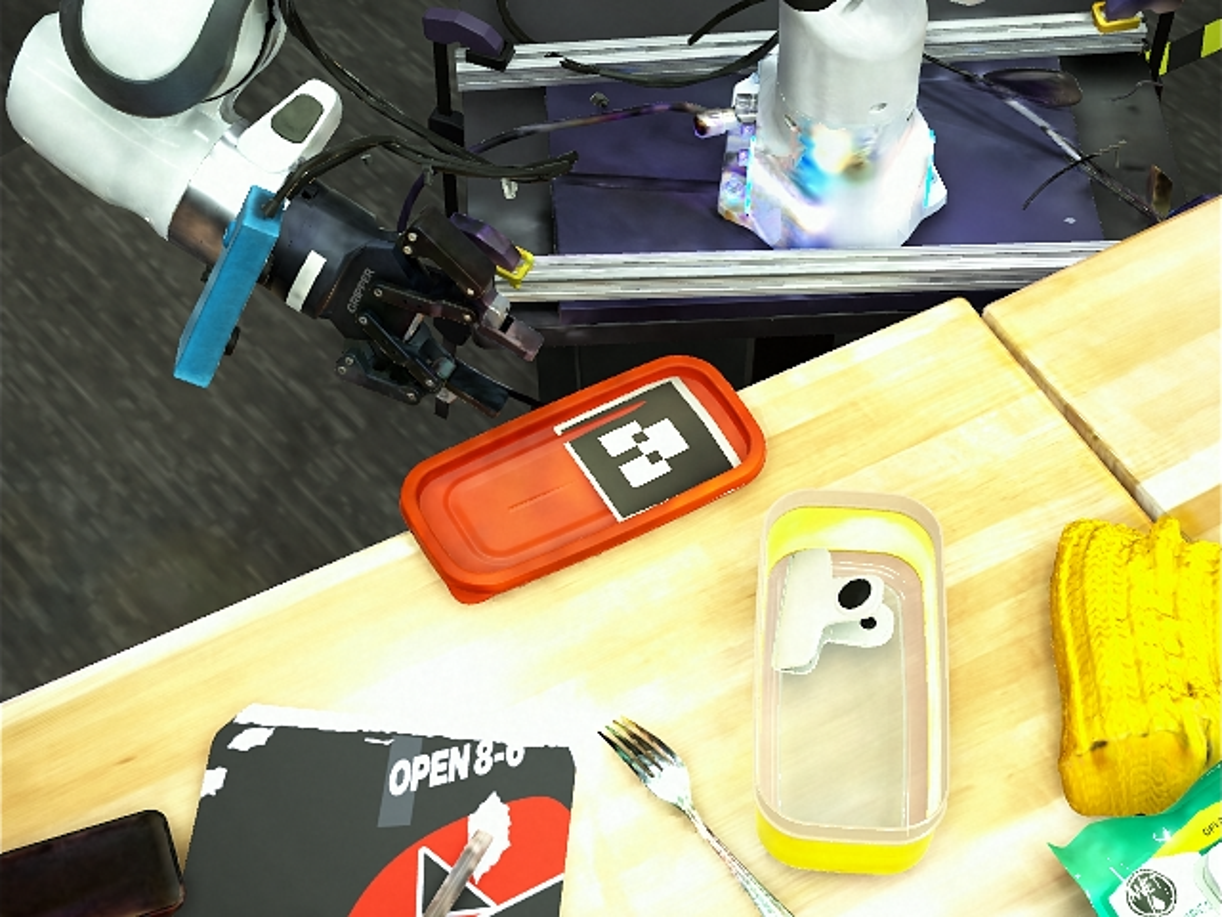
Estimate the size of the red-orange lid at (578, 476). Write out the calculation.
Real size ≈ 24.2 cm
Opposite edges: (418, 545), (746, 405)
Size in the image = √((746 − 418)² + (545 − 405)²) = 357 px
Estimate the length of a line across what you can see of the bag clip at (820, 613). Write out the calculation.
Real size ≈ 7.0 cm
Opposite edges: (781, 606), (893, 626)
Size in the image = √((893 − 781)² + (626 − 606)²) = 114 px
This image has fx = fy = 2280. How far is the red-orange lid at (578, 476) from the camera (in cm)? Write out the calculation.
Depth = focal length × real size ÷ size in the image = 2280 × 24.2 ÷ 357 = 154.6 cm
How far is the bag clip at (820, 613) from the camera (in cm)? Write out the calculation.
Depth = focal length × real size ÷ size in the image = 2280 × 7.0 ÷ 114 = 140.0 cm
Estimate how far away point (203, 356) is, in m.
1.344
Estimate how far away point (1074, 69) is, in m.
2.018
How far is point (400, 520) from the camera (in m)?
2.684
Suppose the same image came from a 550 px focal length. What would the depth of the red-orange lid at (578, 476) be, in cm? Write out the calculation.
Depth = focal length × real size ÷ size in the image = 550 × 24.2 ÷ 357 = 37.3 cm
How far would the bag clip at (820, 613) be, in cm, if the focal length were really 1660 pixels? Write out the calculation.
Depth = focal length × real size ÷ size in the image = 1660 × 7.0 ÷ 114 = 101.9 cm
